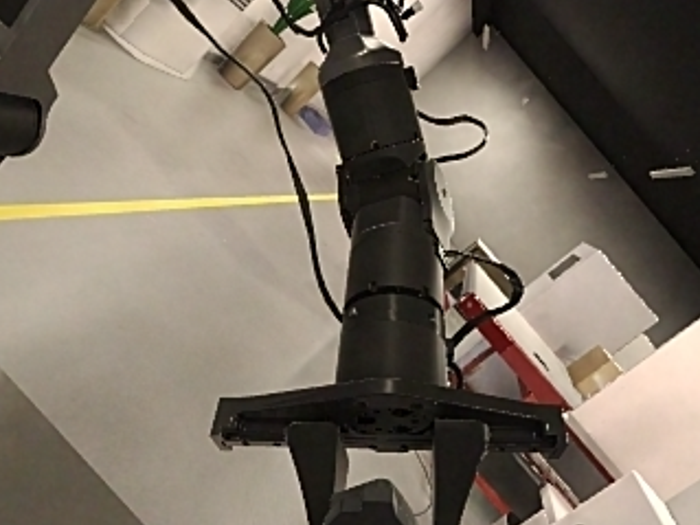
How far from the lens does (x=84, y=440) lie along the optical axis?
1388mm

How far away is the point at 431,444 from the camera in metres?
0.236

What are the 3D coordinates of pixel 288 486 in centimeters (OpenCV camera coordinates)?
(-19.7, 78.7, 182.9)

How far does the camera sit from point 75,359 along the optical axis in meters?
1.547

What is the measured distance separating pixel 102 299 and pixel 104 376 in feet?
1.040

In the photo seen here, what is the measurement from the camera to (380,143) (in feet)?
1.031

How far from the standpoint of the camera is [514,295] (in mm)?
251

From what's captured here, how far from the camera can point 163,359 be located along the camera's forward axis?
5.947 ft

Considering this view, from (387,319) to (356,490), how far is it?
3.86 inches

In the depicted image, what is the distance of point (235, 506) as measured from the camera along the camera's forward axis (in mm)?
1596

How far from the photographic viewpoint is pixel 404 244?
28.5 centimetres

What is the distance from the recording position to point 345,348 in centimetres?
25.8

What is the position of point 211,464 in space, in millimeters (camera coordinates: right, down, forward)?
(-410, 628, 1642)

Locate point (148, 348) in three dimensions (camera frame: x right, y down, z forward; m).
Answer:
(-0.652, 0.289, 1.795)
